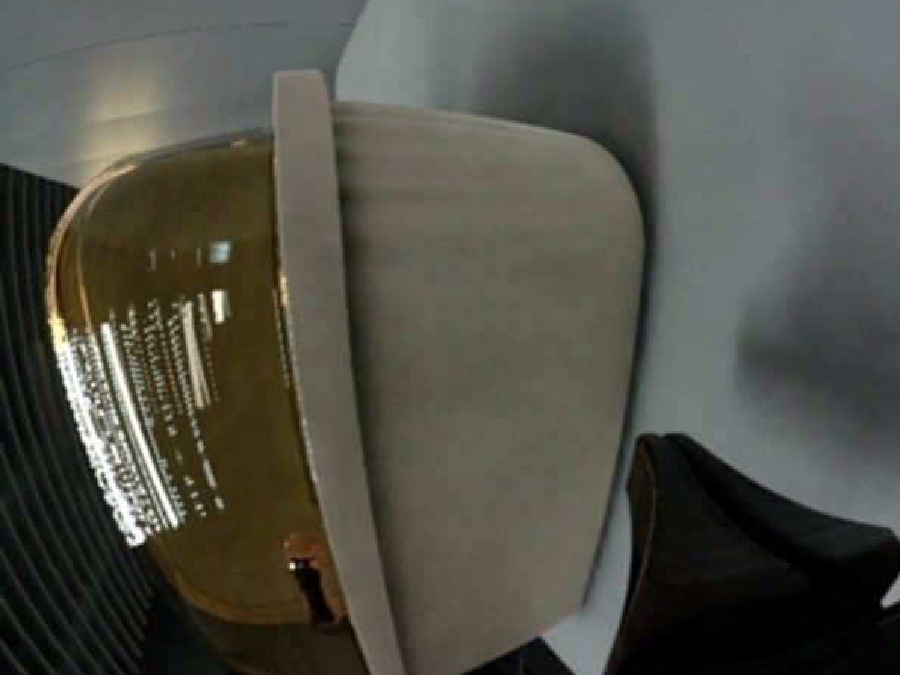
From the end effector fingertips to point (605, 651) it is 20.1cm.
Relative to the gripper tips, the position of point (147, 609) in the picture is lower.
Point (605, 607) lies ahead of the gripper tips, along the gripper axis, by 6.2cm.
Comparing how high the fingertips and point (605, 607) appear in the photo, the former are higher.
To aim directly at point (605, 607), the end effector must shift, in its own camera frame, down.
